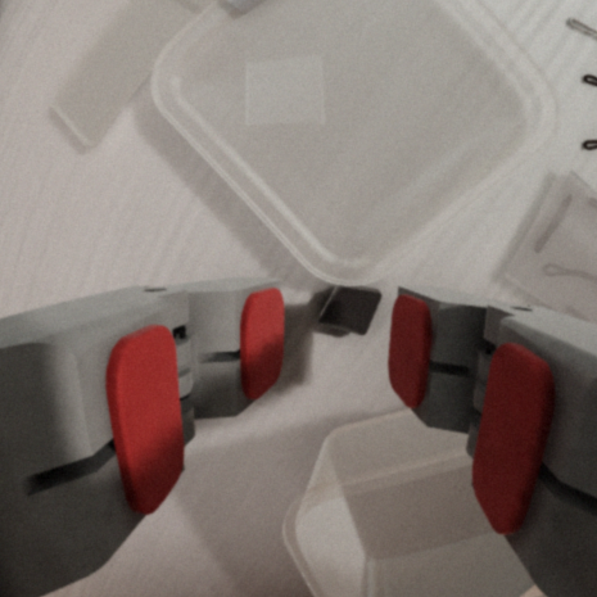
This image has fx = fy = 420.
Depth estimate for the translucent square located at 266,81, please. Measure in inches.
6.5

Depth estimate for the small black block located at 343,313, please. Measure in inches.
7.0

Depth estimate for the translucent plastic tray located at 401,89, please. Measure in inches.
6.5

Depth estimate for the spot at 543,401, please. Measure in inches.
1.9

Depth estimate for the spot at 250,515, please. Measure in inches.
8.6

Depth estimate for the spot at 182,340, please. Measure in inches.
3.8

